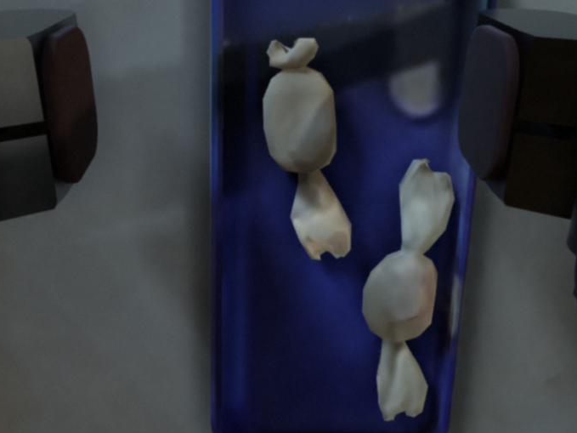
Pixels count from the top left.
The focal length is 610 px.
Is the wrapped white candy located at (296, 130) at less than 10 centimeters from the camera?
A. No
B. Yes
A. No
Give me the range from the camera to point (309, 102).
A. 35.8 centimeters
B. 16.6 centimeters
B. 16.6 centimeters
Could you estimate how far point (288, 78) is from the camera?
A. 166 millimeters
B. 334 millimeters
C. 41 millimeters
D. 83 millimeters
A. 166 millimeters
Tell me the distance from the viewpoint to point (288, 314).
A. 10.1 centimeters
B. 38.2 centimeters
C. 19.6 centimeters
C. 19.6 centimeters
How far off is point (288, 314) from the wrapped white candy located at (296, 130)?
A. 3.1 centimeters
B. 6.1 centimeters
B. 6.1 centimeters
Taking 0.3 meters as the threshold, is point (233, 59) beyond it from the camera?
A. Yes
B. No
B. No
